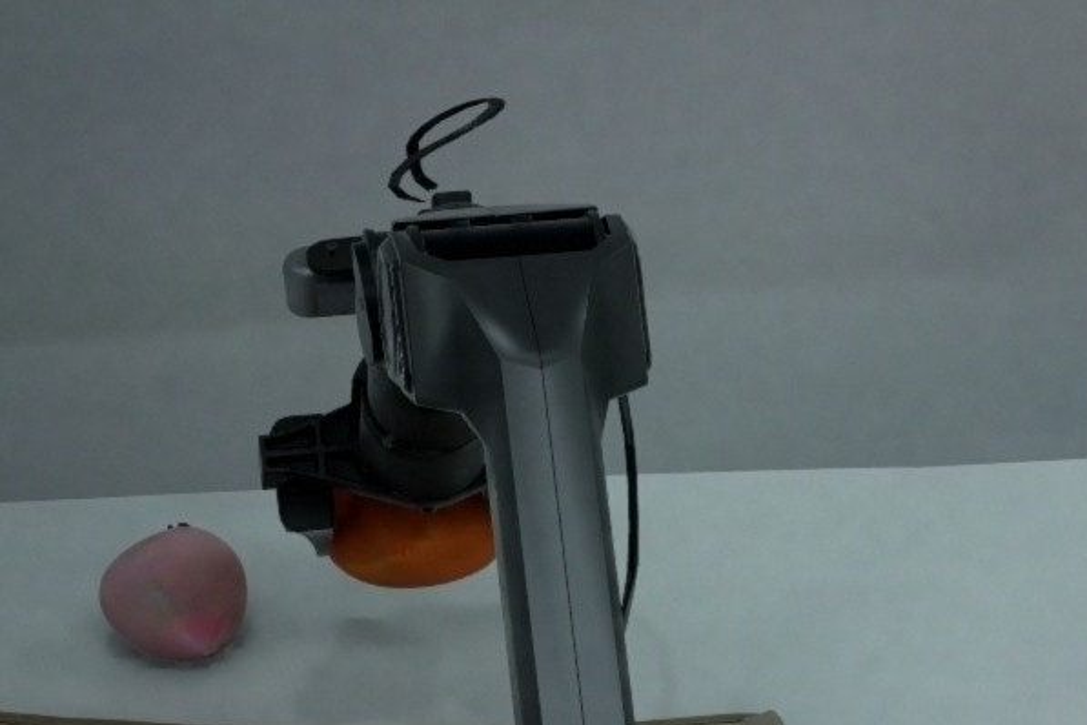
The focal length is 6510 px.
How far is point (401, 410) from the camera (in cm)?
280.2
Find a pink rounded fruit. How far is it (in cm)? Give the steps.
Location: (195, 576)
Opposite edges: (120, 636), (238, 558)
Size in the image = √((238 − 120)² + (636 − 558)²) = 141 px
Actual size ≈ 6.5 cm
Distance = focal length × actual size / size in the image = 6510 × 6.5 / 141 = 300.1 cm
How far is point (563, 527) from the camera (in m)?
2.412
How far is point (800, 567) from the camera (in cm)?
307.1
